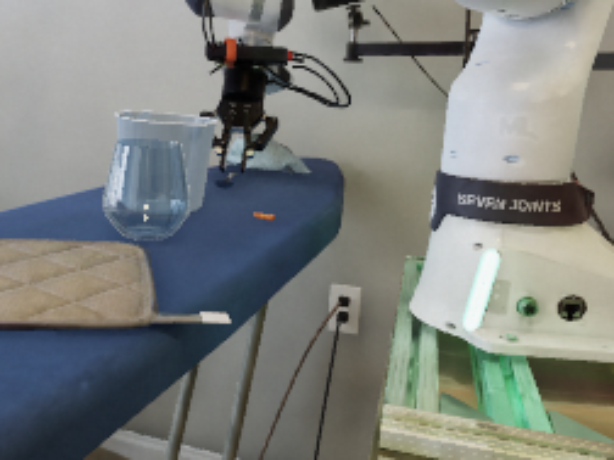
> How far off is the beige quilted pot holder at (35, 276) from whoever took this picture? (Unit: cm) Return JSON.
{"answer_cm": 48.6}
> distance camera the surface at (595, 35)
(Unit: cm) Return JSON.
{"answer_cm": 58.8}
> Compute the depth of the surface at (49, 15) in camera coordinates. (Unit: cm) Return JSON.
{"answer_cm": 153.8}
